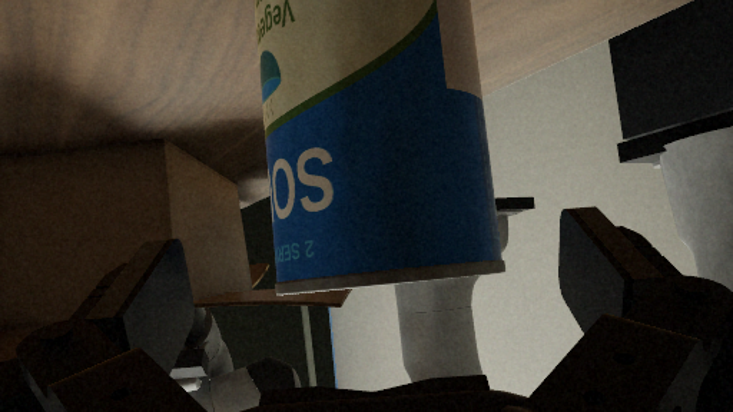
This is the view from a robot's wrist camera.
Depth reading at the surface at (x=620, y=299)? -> 11.1cm
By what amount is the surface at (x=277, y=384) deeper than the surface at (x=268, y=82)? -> 67.2cm
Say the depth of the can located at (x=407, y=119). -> 16.2cm
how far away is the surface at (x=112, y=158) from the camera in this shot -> 40.3cm
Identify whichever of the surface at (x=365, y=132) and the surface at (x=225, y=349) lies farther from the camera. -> The surface at (x=225, y=349)
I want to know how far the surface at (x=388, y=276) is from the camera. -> 15.6cm
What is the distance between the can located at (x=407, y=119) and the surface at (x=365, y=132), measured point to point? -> 1.1cm
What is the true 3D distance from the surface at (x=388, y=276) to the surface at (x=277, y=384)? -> 73.9cm
